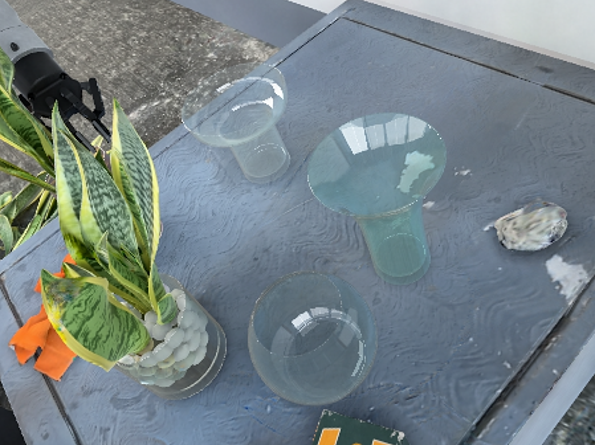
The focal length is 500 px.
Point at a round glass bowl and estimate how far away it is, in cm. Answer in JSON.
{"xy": [306, 342], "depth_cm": 71.6}
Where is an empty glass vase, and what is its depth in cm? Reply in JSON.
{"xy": [225, 109], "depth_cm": 91.7}
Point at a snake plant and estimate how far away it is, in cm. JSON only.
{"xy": [32, 138], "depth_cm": 75.4}
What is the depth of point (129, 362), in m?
0.640
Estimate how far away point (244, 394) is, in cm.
69.9
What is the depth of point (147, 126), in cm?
173.2
